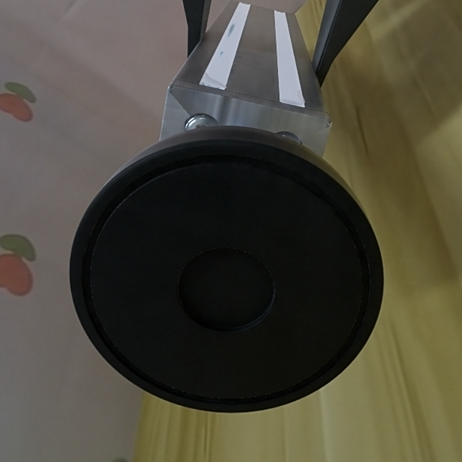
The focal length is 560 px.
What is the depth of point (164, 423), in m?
0.377
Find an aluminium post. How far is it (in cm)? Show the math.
Pixel: (188, 253)
Opposite edges: (141, 151), (380, 310)
Span in the image = √((380 − 141)² + (310 − 151)²) = 287 px
Real span ≈ 5.2 cm
Distance from the camera = focal length × real span ÷ span in the image = 560 × 5.2 ÷ 287 = 10.1 cm
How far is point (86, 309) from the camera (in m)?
0.105
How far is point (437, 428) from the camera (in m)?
0.221
